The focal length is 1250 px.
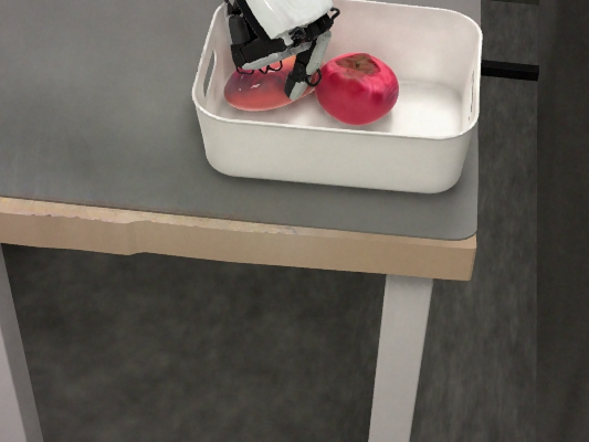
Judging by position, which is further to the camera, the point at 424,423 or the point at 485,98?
the point at 485,98

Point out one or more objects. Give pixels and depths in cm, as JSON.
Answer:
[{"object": "red persimmon", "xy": [366, 97], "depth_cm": 129.0}]

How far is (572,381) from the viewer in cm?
169.2

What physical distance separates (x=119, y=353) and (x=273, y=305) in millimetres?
279

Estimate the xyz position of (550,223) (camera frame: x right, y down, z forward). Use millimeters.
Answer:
(437, 5, 2131)

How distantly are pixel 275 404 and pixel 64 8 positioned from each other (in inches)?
32.46

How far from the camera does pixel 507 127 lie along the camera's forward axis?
2.533 metres

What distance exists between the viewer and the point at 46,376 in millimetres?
2075

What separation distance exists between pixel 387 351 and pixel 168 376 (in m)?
0.748

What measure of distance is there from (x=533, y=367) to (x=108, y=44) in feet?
3.335

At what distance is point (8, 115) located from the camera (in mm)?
1343

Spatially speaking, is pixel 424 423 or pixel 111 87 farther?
pixel 424 423

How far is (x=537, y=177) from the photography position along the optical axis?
7.947ft

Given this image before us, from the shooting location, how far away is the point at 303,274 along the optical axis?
7.359ft

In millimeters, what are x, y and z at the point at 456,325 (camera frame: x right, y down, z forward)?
(281, 181, 2168)

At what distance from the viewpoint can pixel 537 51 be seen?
2.705 m

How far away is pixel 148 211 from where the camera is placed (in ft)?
4.098

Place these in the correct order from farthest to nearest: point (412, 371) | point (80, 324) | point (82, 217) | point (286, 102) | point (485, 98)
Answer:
point (485, 98)
point (80, 324)
point (412, 371)
point (286, 102)
point (82, 217)
